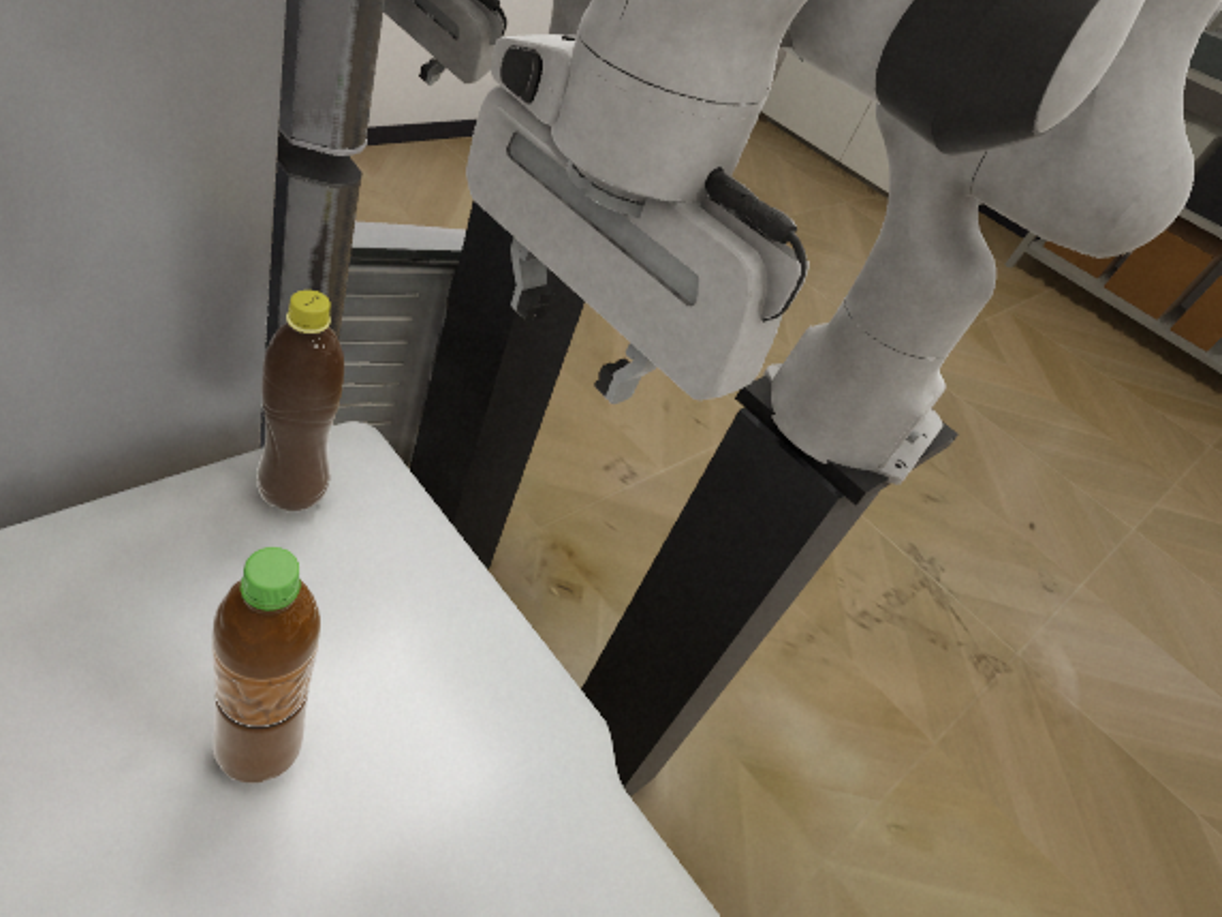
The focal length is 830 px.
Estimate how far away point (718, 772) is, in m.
1.49
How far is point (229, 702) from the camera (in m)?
0.51
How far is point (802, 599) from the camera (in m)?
1.84
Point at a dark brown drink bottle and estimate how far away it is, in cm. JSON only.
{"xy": [315, 383], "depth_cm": 65.4}
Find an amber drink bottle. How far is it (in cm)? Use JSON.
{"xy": [257, 723], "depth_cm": 51.9}
